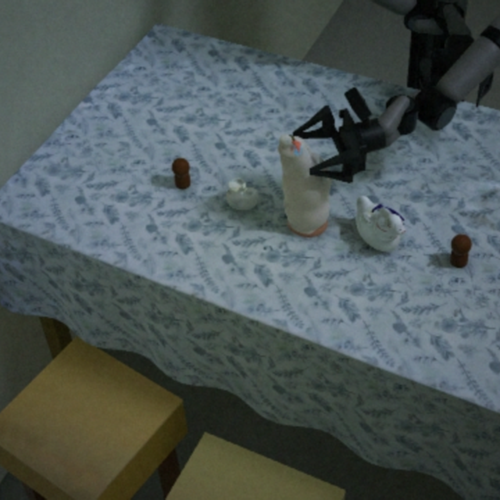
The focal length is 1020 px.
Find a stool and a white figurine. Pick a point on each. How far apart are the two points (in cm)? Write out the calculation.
Stool: pixel (96, 429), depth ≈ 201.9 cm
White figurine: pixel (371, 222), depth ≈ 182.2 cm
Gap across the image ≈ 65.4 cm
Depth gap = 201.9 − 182.2 = 19.7 cm
Straight-line distance = √(gap across the image² + depth gap²) = √(65.4² + 19.7²) = 68.3 cm
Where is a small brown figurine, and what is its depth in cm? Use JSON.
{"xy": [181, 182], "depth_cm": 199.3}
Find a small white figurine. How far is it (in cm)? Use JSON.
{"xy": [235, 199], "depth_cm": 193.7}
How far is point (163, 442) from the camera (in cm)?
205.9
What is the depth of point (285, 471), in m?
1.927
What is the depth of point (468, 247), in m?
1.771
